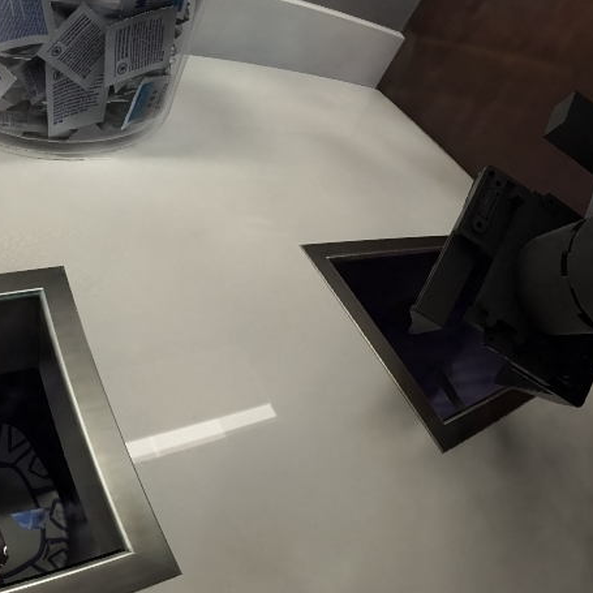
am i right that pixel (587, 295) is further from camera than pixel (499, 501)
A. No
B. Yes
A.
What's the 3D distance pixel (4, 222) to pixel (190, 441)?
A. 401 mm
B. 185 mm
B.
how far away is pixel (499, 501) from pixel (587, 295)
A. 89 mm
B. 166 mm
B.
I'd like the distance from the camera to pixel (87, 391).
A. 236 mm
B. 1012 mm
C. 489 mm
A.
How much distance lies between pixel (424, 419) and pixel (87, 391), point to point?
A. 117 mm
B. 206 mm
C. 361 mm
B.
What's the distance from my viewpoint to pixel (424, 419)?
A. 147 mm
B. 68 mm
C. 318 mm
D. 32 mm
C.
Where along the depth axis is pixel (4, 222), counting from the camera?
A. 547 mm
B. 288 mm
B.
